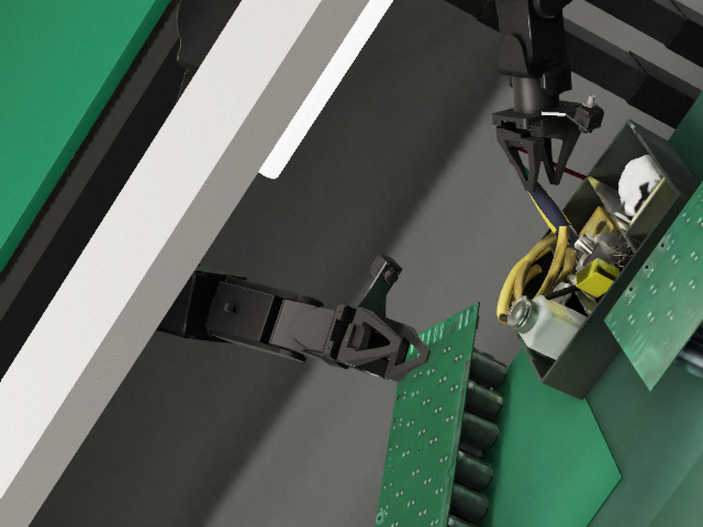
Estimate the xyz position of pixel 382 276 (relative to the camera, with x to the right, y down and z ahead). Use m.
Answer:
(0.037, 0.015, 3.188)

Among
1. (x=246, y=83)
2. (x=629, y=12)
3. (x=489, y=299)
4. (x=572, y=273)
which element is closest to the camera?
(x=246, y=83)

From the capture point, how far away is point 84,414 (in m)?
1.92

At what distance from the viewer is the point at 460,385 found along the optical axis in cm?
341.5

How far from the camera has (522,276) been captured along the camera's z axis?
337.9 centimetres

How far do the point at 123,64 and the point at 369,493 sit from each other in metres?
0.95

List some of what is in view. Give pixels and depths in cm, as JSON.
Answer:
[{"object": "yellow coiled cord", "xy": [525, 276], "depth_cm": 338.1}, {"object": "white bottle", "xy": [556, 322], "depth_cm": 323.1}, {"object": "small yellow box", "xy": [600, 275], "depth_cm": 323.4}]

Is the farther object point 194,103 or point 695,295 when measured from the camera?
point 695,295

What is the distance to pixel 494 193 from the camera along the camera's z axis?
17.055 ft

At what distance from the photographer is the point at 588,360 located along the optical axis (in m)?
3.26

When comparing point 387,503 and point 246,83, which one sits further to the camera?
point 387,503

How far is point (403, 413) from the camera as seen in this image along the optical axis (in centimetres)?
351.1

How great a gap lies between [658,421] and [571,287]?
22.3cm

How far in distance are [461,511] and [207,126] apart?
1546mm

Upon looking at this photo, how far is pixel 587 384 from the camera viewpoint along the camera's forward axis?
10.760 ft

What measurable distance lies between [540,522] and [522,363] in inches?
10.26

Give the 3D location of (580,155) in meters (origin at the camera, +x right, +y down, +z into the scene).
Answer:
(0.425, -0.201, 4.982)

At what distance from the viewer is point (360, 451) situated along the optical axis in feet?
17.19
